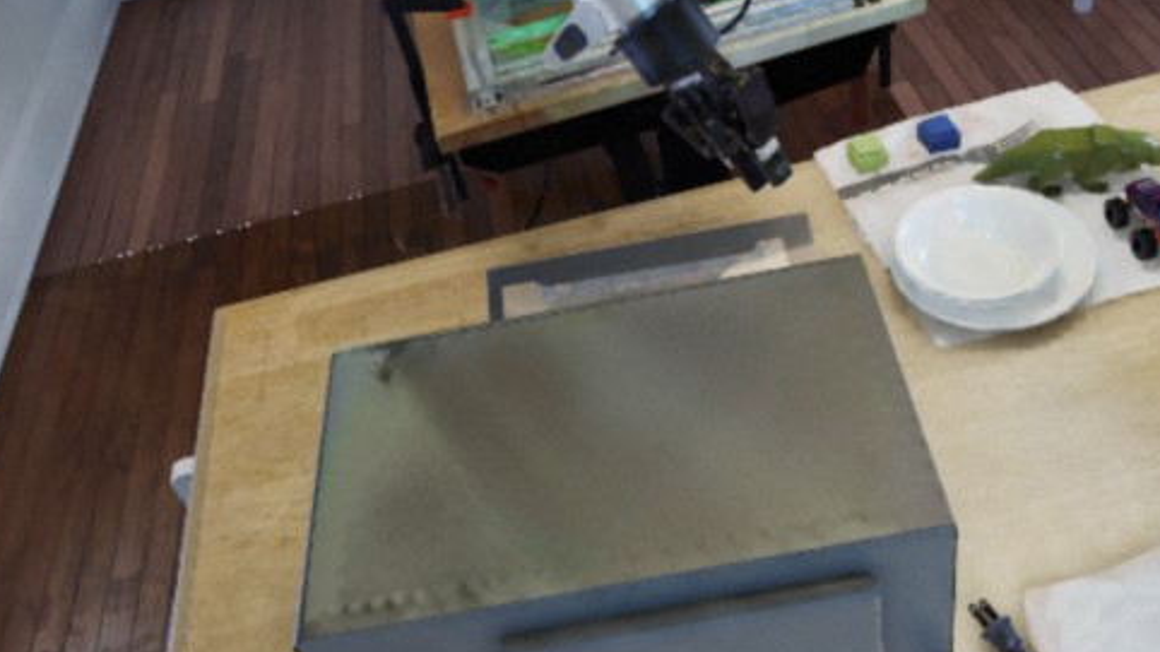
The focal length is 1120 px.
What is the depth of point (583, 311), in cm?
72.9
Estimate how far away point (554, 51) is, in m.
0.91
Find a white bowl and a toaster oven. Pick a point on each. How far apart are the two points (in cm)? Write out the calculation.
White bowl: at (980, 239), depth: about 98.3 cm
Toaster oven: at (509, 561), depth: about 60.3 cm
Gap in the image plane: about 39.9 cm
Depth gap = 98.3 - 60.3 = 38.0 cm
Total distance = sqrt(gap in the image plane^2 + depth gap^2) = sqrt(39.9^2 + 38.0^2) = 55.1 cm
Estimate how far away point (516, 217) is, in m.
2.52
